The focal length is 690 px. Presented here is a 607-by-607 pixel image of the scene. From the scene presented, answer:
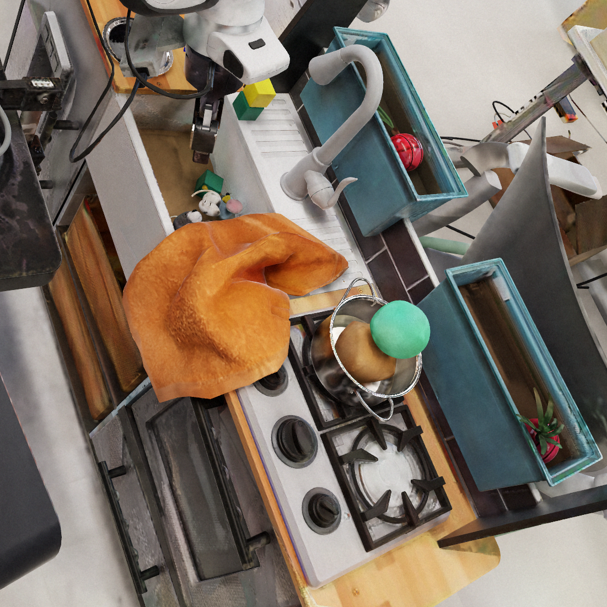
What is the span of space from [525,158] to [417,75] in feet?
4.764

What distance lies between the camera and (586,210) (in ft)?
6.828

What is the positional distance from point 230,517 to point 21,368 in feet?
2.089

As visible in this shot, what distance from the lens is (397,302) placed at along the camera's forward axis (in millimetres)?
757

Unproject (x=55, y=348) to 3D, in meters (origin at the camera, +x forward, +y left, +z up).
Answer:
(1.287, 0.465, -0.084)

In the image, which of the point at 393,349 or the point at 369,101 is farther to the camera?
the point at 369,101

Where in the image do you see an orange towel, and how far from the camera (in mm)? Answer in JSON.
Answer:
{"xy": [223, 337], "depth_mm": 764}

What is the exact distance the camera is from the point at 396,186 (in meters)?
0.855

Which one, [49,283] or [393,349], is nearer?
[393,349]

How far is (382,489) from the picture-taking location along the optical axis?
0.804 m

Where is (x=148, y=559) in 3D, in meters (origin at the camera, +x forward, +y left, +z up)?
(1.069, 0.239, -0.395)

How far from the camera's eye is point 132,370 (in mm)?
1037

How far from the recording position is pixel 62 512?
1174 millimetres

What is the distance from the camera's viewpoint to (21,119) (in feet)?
2.064

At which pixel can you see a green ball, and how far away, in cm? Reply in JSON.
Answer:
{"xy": [400, 326], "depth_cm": 73.7}

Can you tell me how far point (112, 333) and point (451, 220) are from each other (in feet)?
1.988

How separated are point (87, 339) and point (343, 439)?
1.786 feet

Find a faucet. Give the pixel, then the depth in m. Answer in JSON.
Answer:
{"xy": [335, 60], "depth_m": 0.855}

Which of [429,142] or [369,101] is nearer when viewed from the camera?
[369,101]

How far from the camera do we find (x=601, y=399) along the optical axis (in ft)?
2.699
